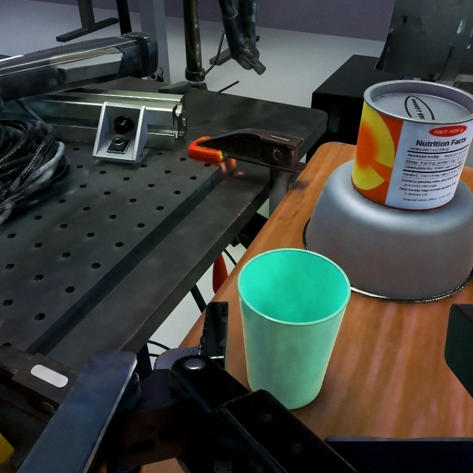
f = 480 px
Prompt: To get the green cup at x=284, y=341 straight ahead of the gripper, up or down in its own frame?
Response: down

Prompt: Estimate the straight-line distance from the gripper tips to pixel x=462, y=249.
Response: 16.1 cm

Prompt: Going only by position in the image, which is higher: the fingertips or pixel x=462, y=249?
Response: pixel x=462, y=249

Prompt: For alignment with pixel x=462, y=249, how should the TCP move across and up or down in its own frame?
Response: 10.1 cm to the right, 1.4 cm down

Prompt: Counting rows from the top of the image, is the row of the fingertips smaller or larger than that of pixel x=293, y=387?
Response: smaller

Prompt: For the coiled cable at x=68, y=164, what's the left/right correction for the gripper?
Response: 18.0 cm to the left

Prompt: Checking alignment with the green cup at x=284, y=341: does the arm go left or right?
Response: left

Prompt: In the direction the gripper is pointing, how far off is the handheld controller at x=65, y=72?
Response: 29.4 cm

